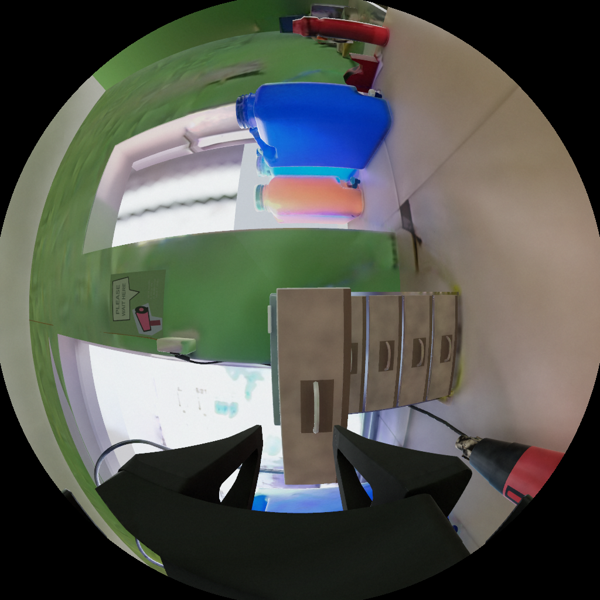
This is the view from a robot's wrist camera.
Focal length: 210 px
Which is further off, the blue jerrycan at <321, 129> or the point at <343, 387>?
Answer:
the blue jerrycan at <321, 129>
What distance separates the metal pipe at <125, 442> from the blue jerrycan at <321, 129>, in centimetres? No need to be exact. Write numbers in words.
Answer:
one hundred two centimetres
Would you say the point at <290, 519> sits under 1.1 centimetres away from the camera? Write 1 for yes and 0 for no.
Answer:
0
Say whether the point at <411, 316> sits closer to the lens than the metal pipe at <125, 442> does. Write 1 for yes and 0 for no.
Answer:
1
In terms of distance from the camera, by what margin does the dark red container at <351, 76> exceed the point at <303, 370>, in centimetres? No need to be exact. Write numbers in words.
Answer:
twenty-seven centimetres
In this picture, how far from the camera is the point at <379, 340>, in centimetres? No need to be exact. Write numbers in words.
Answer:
twenty-six centimetres
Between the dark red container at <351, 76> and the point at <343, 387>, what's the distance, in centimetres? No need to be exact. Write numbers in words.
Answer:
eighty-five centimetres
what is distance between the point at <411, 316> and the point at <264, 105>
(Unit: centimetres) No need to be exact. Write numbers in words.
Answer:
fifty-seven centimetres
